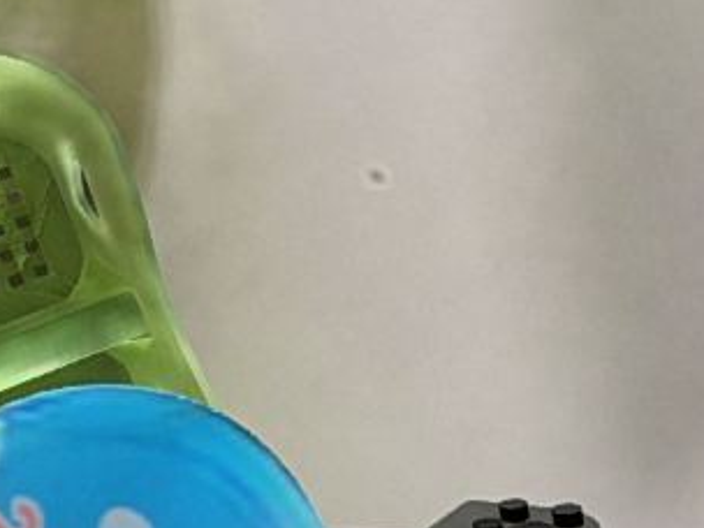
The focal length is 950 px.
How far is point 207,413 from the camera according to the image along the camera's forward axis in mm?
134

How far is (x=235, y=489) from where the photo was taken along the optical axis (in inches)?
5.35

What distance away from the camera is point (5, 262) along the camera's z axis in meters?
0.24

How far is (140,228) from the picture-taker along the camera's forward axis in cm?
18.8

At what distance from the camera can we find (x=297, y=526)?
0.456 ft

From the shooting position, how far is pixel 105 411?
0.424 ft

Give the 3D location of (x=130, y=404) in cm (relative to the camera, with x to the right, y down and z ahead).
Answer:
(-3.1, 2.0, 13.0)

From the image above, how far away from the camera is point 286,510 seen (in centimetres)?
13.8

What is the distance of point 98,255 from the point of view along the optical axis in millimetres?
229

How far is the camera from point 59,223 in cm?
24.1
